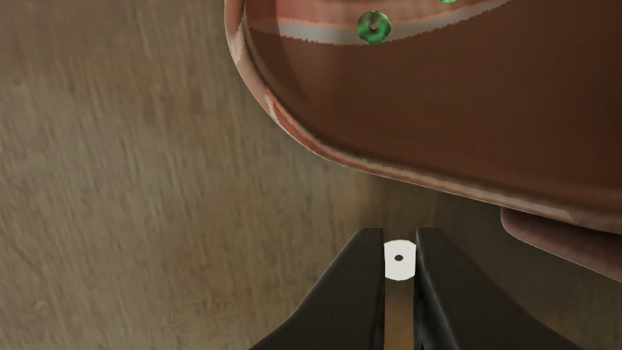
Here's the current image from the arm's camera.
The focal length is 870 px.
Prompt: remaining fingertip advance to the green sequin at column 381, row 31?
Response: 2.3 inches

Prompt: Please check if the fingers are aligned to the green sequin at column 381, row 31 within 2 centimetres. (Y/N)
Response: Y

